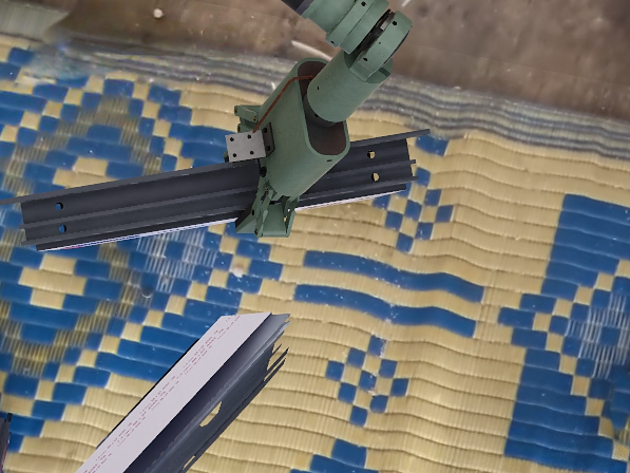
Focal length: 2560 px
**Work out how far the aluminium profile seen at <99, 218> is from the camera's viewpoint. Give it in cm.**
244

**Camera-to-surface at <327, 189> range? Give it in cm.**
244

**How far apart are the surface at <301, 101> and the aluminium profile seen at <99, 218> in real space, point to point? Give it in cm.**
26

**Depth reading at the surface at <326, 114>? Give it in cm.**
226

